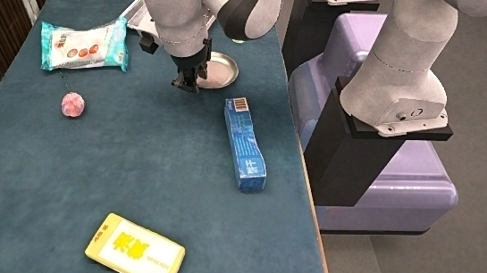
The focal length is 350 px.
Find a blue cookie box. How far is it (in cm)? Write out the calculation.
Position in the image: (242, 154)
Opposite edges: (230, 146), (256, 141)
Apparent span = √((256 - 230)² + (146 - 141)²) = 26 px
Actual span ≈ 5.1 cm
Depth = focal length × actual span / apparent span = 350 × 5.1 / 26 = 68.7 cm
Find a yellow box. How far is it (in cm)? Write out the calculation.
Position in the image: (151, 255)
Opposite edges: (96, 231), (176, 272)
Apparent span = √((176 - 96)² + (272 - 231)²) = 90 px
Actual span ≈ 15.0 cm
Depth = focal length × actual span / apparent span = 350 × 15.0 / 90 = 58.3 cm
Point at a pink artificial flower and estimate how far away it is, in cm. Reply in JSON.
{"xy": [73, 103], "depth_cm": 73.1}
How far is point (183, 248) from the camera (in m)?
0.57
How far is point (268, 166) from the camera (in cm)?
69.4
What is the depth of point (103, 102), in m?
0.79
